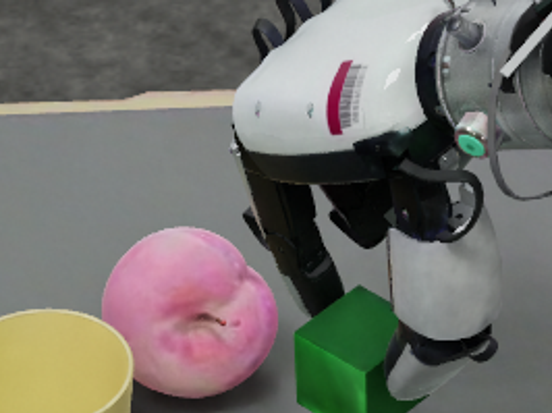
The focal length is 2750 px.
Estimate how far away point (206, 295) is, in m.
1.22
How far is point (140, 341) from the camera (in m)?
1.21
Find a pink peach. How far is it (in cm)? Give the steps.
Position in the image: (167, 308)
Edges: (148, 236), (232, 387)
Size in the image = sqrt((232 - 148)^2 + (387 - 236)^2) = 173 px
Actual size ≈ 7.7 cm
Distance = focal length * actual size / size in the image = 2750 * 7.7 / 173 = 122.4 cm
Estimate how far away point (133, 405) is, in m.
1.25
